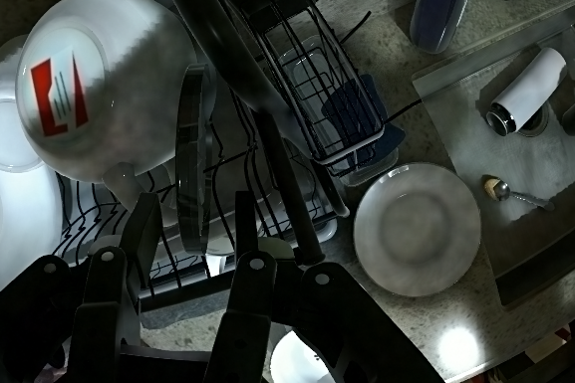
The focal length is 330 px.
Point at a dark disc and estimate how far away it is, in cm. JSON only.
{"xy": [193, 159], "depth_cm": 12.9}
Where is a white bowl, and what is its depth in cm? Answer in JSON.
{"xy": [441, 241], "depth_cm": 40.8}
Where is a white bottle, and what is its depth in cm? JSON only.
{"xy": [523, 104], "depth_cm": 43.7}
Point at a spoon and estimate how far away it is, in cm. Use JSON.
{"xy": [496, 190], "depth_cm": 50.1}
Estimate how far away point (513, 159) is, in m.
0.497
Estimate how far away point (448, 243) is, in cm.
40.0
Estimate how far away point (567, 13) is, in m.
0.368
